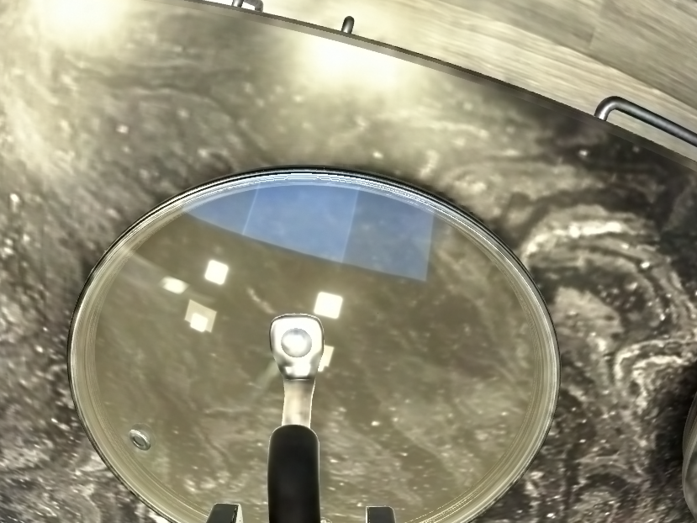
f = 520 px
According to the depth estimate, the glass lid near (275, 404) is 14.0 cm from the camera.
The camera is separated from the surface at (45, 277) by 15.5 cm.
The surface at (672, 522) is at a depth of 22.1 cm.
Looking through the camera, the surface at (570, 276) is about 15.7 cm away.
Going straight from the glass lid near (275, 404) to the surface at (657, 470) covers 18.6 cm.
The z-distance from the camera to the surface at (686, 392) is 18.1 cm.
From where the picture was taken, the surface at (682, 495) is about 21.1 cm away.
